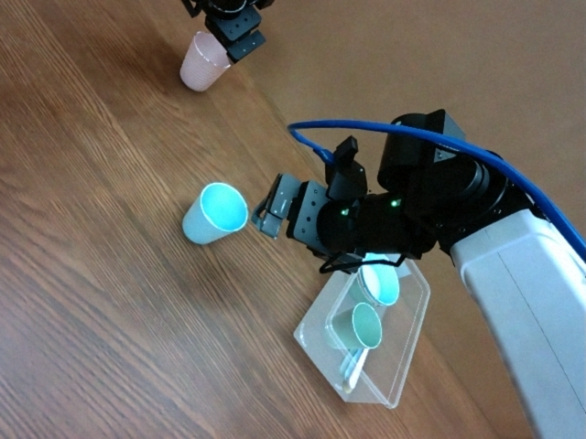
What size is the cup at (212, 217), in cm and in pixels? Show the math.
Actual size ≈ 10.1 cm
Edges: (190, 240), (238, 193)
Size in the image = √((238 - 190)² + (240 - 193)²) = 67 px
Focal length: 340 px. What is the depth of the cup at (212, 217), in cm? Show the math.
Depth = focal length · actual size / size in the image = 340 · 10.1 / 67 = 51.3 cm
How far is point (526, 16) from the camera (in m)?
0.516
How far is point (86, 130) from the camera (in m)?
0.482
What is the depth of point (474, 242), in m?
0.203
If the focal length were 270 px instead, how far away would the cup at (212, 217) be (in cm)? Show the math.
Depth = focal length · actual size / size in the image = 270 · 10.1 / 67 = 40.7 cm
